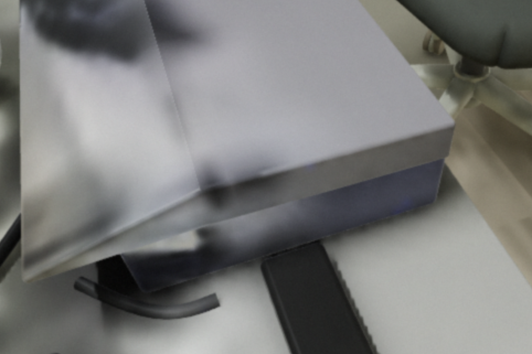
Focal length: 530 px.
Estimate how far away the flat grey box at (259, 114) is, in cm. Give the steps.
True size ≈ 16.3 cm
Edges: (19, 117), (449, 113)
Size in pixels = sqrt((449 - 19)^2 + (117 - 113)^2) = 430 px
Distance from the camera = focal length * true size / size in pixels = 530 * 16.3 / 430 = 20.1 cm
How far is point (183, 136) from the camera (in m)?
0.177
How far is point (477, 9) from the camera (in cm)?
78.2
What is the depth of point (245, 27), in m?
0.216
